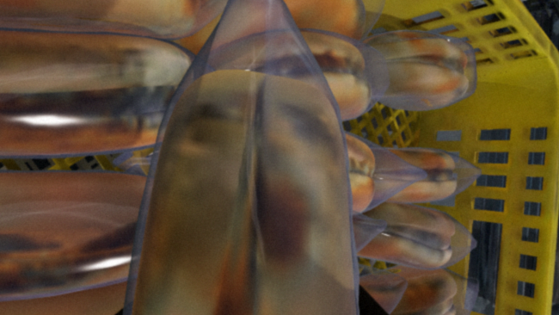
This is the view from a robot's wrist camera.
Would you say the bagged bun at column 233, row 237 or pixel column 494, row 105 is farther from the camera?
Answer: Pixel column 494, row 105
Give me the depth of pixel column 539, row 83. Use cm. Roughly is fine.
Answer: ~40 cm
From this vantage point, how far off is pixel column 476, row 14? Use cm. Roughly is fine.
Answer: ~31 cm
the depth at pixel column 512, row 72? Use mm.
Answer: ~406 mm
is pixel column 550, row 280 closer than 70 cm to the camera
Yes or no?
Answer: Yes
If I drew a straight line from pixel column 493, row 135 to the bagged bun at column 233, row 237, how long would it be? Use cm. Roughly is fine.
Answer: ~131 cm
